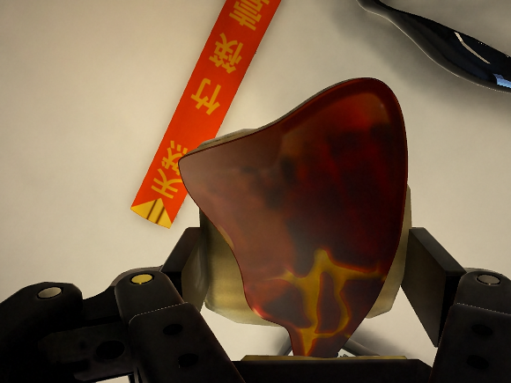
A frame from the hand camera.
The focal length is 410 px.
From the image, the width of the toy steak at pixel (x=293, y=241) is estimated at 0.055 meters.
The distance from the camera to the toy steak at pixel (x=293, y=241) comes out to 0.124 meters.
